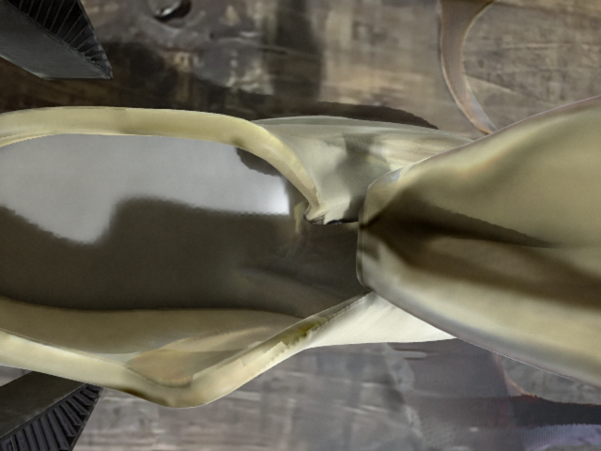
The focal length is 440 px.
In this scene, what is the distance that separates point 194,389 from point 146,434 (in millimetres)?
138

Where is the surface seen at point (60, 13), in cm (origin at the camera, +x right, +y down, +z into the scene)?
(-7.4, -6.5, 13.4)

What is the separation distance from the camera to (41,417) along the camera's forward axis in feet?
0.409

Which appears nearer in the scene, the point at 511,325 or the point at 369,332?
the point at 511,325

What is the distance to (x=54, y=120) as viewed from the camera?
0.126 metres

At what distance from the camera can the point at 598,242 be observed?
0.347 feet

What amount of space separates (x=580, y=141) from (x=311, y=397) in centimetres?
18.6

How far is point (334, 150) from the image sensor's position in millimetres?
175

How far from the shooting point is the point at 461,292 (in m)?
0.128

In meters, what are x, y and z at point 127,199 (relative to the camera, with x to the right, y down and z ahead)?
(-0.078, -0.012, 0.195)

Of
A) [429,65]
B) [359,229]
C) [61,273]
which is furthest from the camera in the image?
[429,65]

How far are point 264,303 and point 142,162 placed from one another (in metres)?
0.085

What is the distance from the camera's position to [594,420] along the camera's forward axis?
10.33 inches

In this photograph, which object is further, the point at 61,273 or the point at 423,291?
the point at 61,273

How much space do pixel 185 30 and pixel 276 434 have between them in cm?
21.8

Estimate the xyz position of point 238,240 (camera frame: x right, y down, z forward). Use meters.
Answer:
(-0.028, 0.007, 0.202)

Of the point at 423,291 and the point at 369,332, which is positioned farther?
the point at 369,332

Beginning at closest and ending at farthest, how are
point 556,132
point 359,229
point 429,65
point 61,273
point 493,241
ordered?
point 556,132 → point 493,241 → point 359,229 → point 61,273 → point 429,65

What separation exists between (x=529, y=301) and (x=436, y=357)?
0.148 m

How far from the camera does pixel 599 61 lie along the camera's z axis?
0.881 ft

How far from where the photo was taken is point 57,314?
0.587ft

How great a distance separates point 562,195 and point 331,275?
0.120m

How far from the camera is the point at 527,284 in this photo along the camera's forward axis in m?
0.114
